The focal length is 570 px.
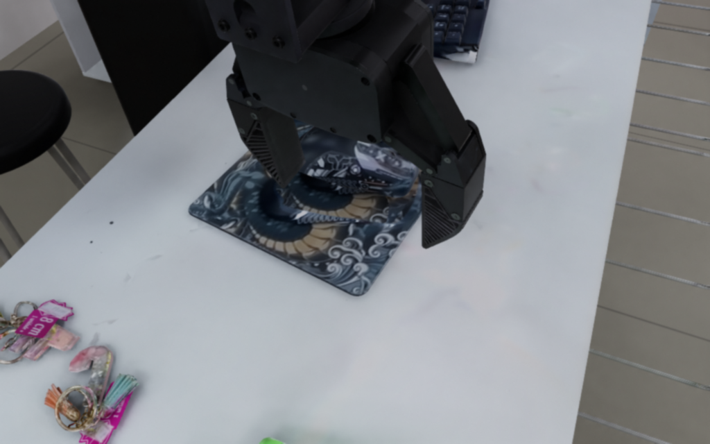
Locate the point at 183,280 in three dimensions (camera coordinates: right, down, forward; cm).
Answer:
(-14.0, 4.8, 46.8)

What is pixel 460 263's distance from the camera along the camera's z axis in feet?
1.542

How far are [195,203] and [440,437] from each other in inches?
11.56

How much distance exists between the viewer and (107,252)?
0.490 metres

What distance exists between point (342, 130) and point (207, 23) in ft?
1.787

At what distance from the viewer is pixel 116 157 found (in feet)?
1.874

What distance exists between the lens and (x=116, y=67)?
816mm

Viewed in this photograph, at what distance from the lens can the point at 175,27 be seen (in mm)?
733

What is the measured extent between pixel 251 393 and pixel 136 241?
0.182 m

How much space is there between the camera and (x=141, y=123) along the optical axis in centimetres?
89.0

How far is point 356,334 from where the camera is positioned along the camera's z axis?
16.91 inches

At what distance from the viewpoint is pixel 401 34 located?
0.822ft

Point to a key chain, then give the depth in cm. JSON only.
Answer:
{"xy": [56, 401], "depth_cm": 38.8}

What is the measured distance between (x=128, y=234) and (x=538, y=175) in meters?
0.375

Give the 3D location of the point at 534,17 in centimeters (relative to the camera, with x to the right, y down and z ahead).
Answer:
(22.5, -25.6, 71.9)

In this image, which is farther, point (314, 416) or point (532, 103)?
point (532, 103)

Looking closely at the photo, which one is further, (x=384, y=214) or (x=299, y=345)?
(x=384, y=214)

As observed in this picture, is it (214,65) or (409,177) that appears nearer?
(409,177)
